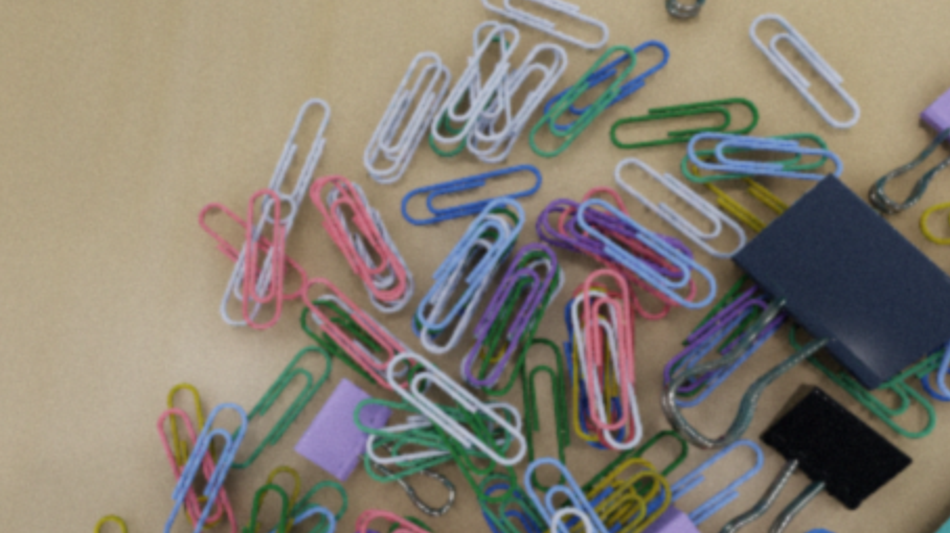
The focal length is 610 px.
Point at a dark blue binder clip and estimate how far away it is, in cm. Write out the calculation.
Location: (835, 241)
Opposite edges: (682, 438), (910, 241)
Apparent size = √((910 − 682)² + (438 − 241)²) = 301 px
Actual size ≈ 4.8 cm
Depth = focal length × actual size ÷ apparent size = 610 × 4.8 ÷ 301 = 9.7 cm
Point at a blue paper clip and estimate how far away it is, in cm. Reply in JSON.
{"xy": [768, 168], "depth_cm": 11.3}
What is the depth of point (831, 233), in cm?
10.1
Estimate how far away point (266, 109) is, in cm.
13.0
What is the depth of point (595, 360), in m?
0.10
